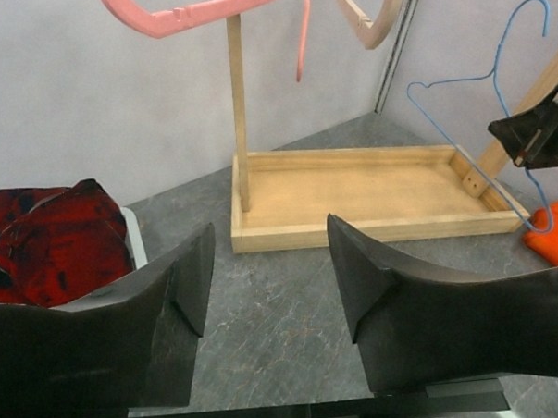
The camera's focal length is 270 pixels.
the thin blue hanger at (494,76) depth (centimetres):
37
the beige hanger at (353,17) observed depth (centimetres):
23
the point at (90,335) distance from viewpoint (centimetres):
5
the thin pink hanger at (301,48) distance to camera (centimetres):
18
range to the thick pink hanger at (132,18) (centimetres):
16
the point at (196,318) camera distance (centimetres):
11
the point at (89,209) range from camera (centimetres):
35
